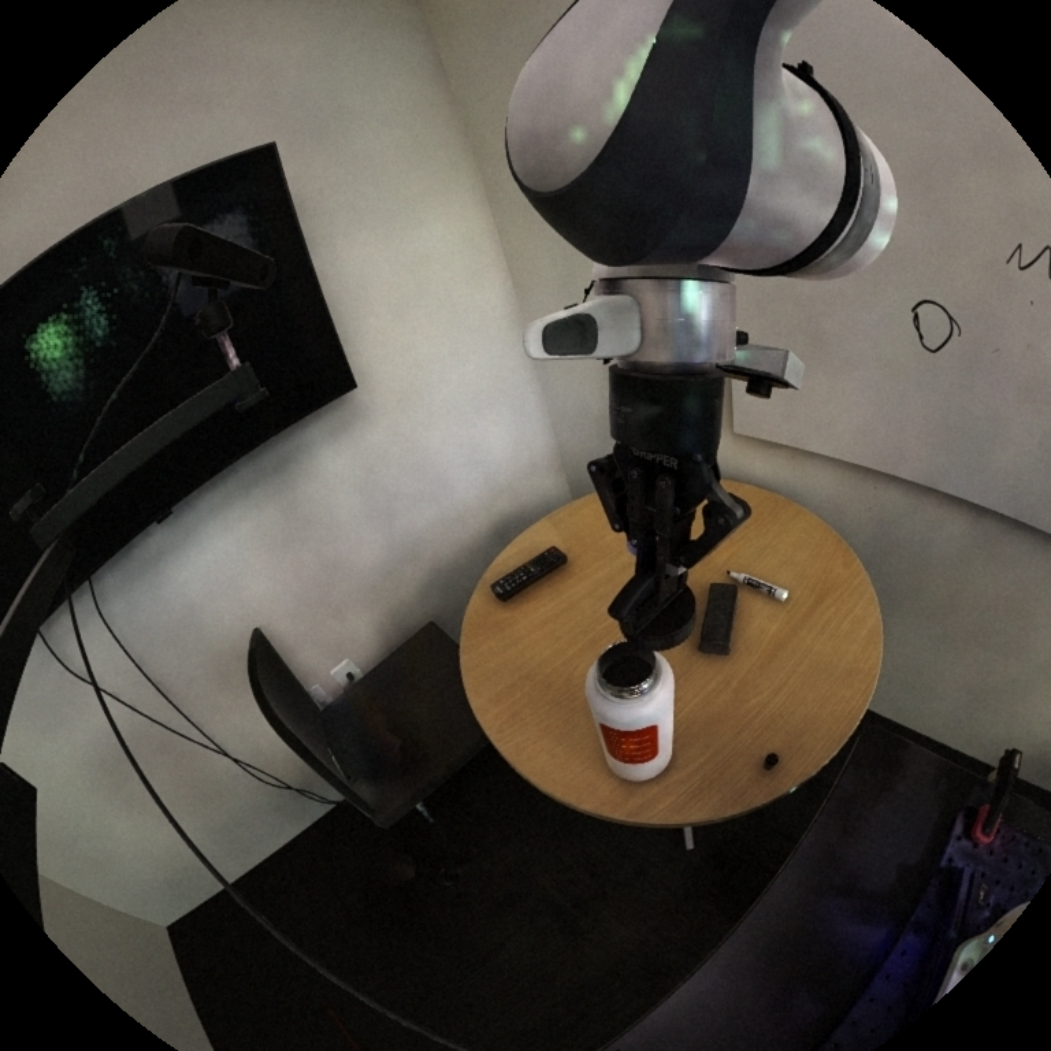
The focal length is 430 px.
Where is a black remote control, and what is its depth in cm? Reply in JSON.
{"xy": [509, 582], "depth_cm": 82.3}
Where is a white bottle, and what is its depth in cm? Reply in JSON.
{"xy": [638, 713], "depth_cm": 37.2}
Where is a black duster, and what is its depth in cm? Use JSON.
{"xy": [713, 637], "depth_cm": 60.1}
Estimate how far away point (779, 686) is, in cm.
52.7
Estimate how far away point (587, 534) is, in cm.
91.5
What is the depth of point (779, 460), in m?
0.817
